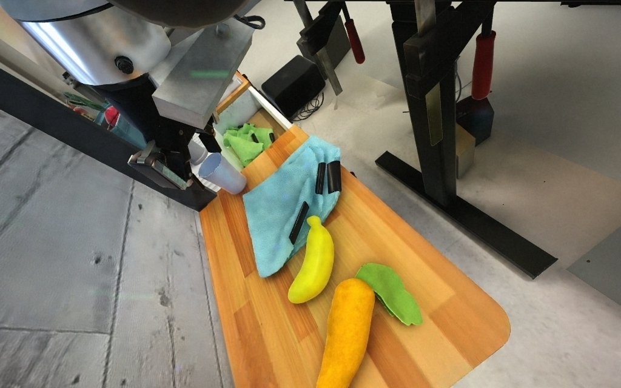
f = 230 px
Q1. Is the yellow banana at pixel (321, 271) nearer to the camera than the blue towel at pixel (315, 187), or the other way round?
A1. The yellow banana

Q2. Which object has the greater depth, the orange carrot at pixel (389, 285) or the black case at pixel (289, 92)?
A2. The black case

Q3. Give the depth of the point at (108, 19) relative to the camera.
A3. 16.1 cm

Q4. Let me know the depth of the red radish at pixel (110, 113).
A4. 49.7 cm

Q5. How far away does the light blue cup at pixel (217, 169) sit from the point where this was shot?
A5. 34.8 cm

Q6. From this vantage point, how far off is the point at (142, 287)?
A6. 23.7 cm

Q7. Measure how far the yellow banana at pixel (321, 271) and the light blue cup at pixel (217, 169) are from each other.
A7. 22.6 cm

Q8. Is the point at (276, 296) set back farther from the camera than the point at (344, 315)? (Y/N)
A8. Y

